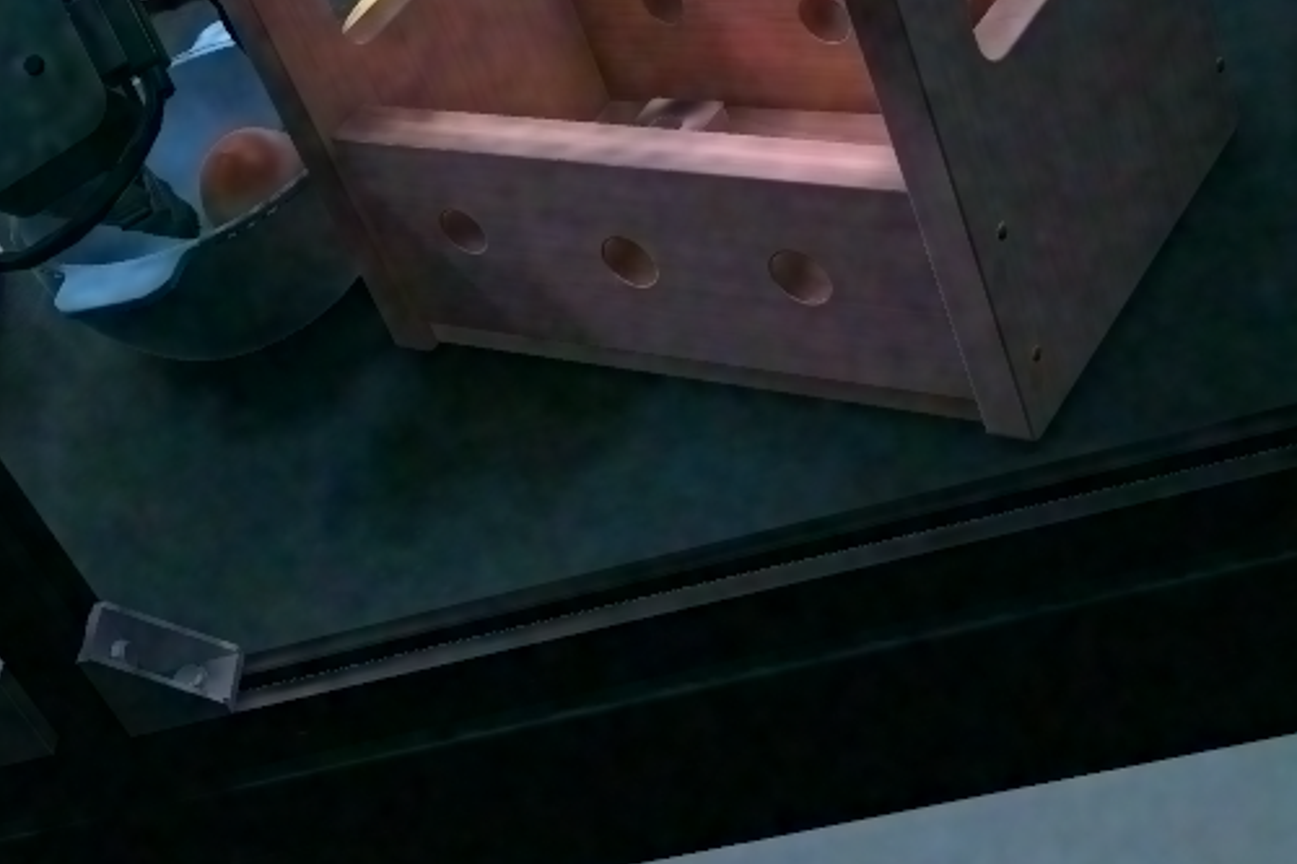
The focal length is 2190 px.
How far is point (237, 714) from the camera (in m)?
0.524
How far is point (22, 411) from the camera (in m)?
0.700
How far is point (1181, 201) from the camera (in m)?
0.554
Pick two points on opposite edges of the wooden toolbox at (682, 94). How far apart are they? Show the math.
Real span ≈ 24.0 cm
Edge pixels: (291, 138), (1221, 35)
Apparent span = √((1221 − 291)² + (138 − 35)²) = 936 px
